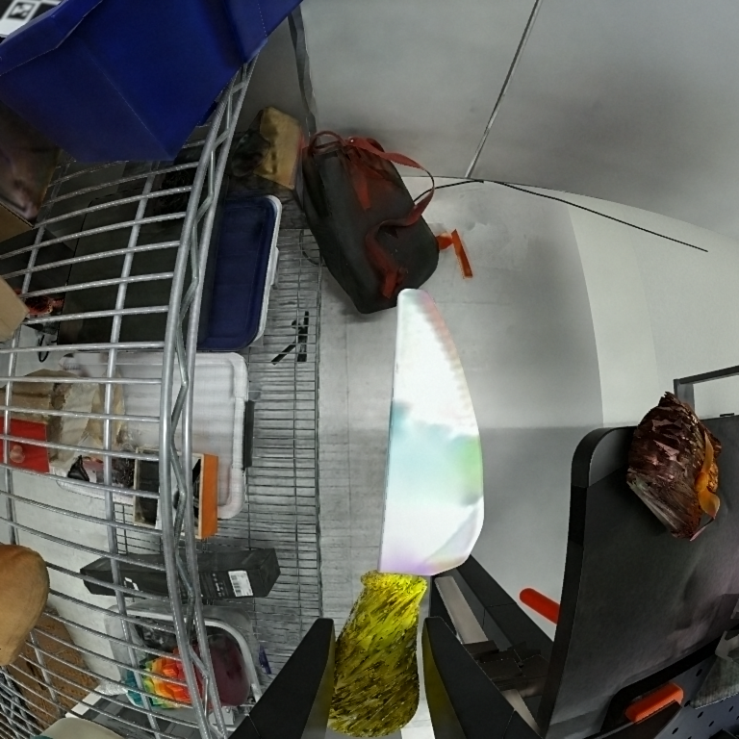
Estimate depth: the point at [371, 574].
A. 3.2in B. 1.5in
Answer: A
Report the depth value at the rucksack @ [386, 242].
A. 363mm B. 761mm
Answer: B
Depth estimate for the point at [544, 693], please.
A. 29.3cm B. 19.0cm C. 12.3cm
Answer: C
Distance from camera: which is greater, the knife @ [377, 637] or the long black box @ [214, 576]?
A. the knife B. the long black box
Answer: B
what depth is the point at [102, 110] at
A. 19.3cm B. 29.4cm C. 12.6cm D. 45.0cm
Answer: C
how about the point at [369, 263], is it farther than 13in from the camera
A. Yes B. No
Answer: A
